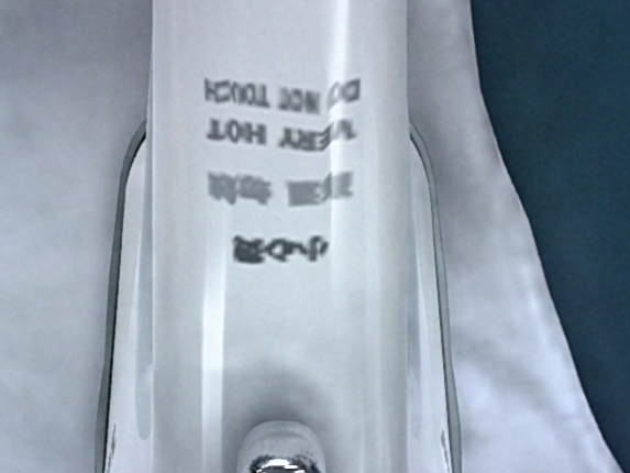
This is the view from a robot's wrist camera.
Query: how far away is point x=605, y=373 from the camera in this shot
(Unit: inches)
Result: Approximately 9.7 inches.
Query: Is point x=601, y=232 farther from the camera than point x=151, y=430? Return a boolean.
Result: True
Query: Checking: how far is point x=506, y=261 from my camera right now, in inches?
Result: It's about 9.3 inches away.
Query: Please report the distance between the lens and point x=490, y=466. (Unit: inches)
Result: That's 9.9 inches.
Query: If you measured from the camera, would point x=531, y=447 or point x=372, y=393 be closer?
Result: It looks like point x=372, y=393 is nearer.
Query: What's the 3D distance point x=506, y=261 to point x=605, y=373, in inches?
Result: Roughly 1.3 inches.
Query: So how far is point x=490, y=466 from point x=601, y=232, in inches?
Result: 2.2 inches or so.
